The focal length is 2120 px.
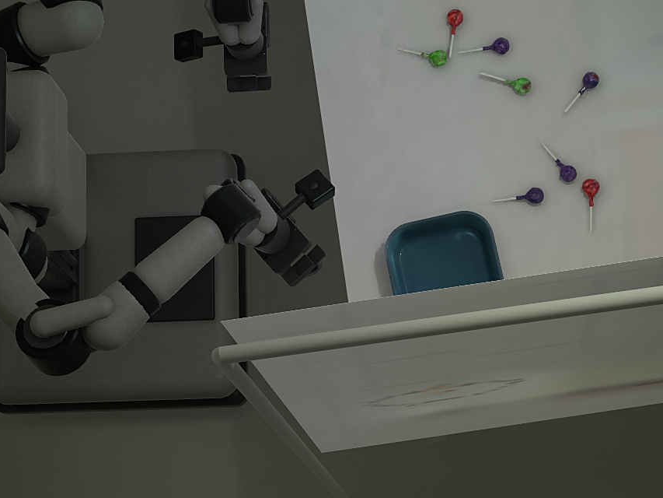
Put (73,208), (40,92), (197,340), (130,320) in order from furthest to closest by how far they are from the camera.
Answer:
(197,340), (73,208), (40,92), (130,320)

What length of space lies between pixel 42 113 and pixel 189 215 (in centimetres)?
97.6

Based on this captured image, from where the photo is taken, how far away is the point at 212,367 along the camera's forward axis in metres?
3.893

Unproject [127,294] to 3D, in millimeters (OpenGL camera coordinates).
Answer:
(-266, -59, -2759)

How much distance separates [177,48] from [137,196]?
2.630ft

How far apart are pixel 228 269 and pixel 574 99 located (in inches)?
33.98

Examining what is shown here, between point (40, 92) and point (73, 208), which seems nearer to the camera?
point (40, 92)

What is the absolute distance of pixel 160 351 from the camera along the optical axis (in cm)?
390.8

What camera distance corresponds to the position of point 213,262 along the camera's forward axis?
12.889 feet

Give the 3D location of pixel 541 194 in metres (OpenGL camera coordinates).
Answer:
(0.330, 0.085, -3.331)

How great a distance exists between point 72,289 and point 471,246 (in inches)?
34.16

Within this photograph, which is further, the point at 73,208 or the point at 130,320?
the point at 73,208

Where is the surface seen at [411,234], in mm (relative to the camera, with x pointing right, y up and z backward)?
(126, 23, -3338)

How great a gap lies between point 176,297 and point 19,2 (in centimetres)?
98.3

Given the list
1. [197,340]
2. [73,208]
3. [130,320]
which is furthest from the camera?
[197,340]

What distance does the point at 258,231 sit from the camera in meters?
2.890

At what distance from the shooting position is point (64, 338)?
9.027ft

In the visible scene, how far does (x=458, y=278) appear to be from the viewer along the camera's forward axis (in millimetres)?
3335

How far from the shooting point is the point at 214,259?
154.78 inches

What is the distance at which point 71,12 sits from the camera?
2.993 m

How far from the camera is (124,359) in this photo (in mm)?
3911

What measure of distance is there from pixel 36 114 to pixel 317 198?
1.392 feet

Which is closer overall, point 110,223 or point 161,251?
point 161,251
